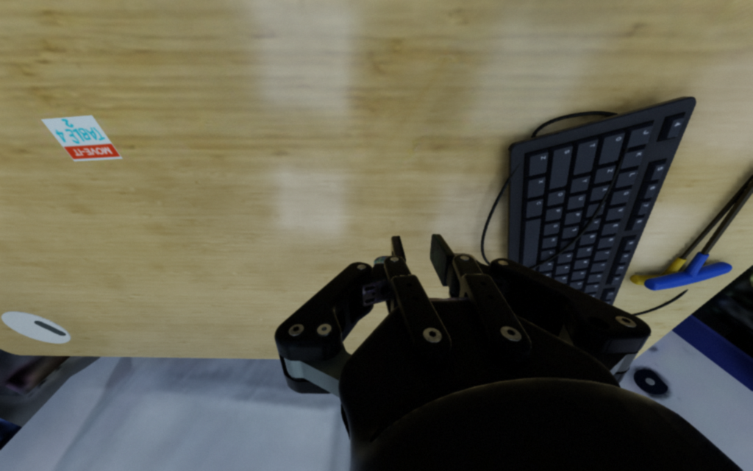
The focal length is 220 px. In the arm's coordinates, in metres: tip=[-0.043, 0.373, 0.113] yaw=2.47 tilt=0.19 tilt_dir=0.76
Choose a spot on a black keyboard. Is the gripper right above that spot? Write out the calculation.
Black keyboard: pixel (552, 178)
Spot straight below the gripper: (404, 197)
Error right in the picture ~ 0.137 m
Error up in the picture ~ 0.027 m
Picture right, in the arm's axes = (cos(yaw), sin(yaw)) = (cos(2.47), sin(2.47)) = (-0.783, 0.622)
Picture up, in the arm's axes = (-sin(yaw), cos(yaw)) = (-0.622, -0.783)
Move = error right * picture right + error up * picture up = 0.137 * (-0.783, 0.622) + 0.027 * (-0.622, -0.783) = (-0.124, 0.064) m
New position = tip + move = (-0.043, 0.373) + (-0.124, 0.064) = (-0.167, 0.437) m
Distance to move = sqrt((-0.124)**2 + 0.064**2) = 0.140 m
Lined up (within 0.02 m)? 0.140 >= 0.02, so no
